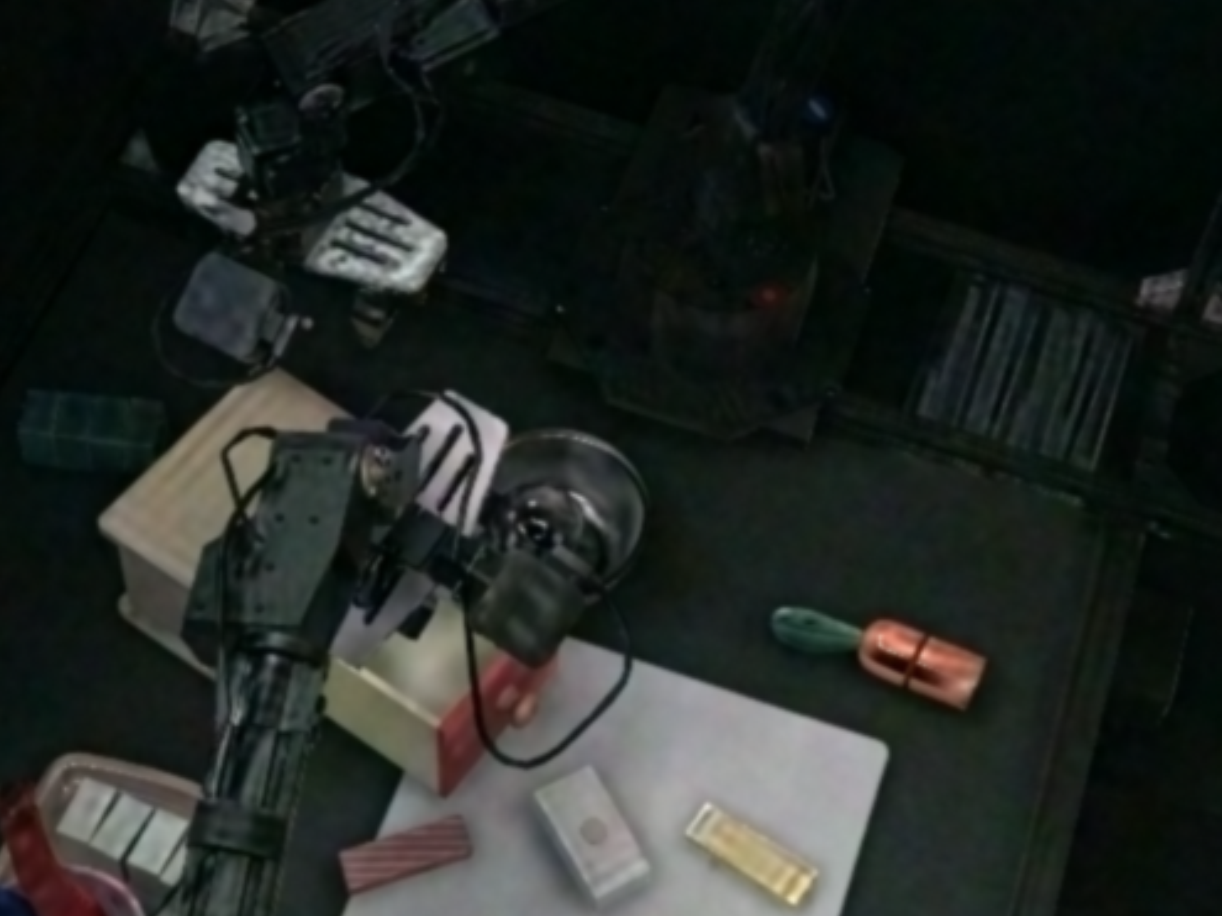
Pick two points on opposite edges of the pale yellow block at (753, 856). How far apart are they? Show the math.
True size: about 7.9 cm
Edges: (696, 818), (806, 892)
Size in pixels = sqrt((806 - 696)^2 + (892 - 818)^2) = 133 px
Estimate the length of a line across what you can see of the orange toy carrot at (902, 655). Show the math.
True size: about 13.3 cm
Edges: (777, 610), (977, 682)
Size in pixels = sqrt((977 - 777)^2 + (682 - 610)^2) = 213 px
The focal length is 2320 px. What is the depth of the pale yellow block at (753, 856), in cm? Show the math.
Distance = focal length * true size / size in pixels = 2320 * 7.9 / 133 = 137.8 cm
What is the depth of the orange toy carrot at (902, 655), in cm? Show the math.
Distance = focal length * true size / size in pixels = 2320 * 13.3 / 213 = 144.9 cm
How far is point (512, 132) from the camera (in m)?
1.69
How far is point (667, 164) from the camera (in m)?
1.65
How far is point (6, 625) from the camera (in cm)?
143.0
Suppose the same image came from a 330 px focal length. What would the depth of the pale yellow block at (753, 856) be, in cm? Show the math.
Distance = focal length * true size / size in pixels = 330 * 7.9 / 133 = 19.6 cm
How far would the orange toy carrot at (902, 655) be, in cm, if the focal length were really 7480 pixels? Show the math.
Distance = focal length * true size / size in pixels = 7480 * 13.3 / 213 = 467.1 cm
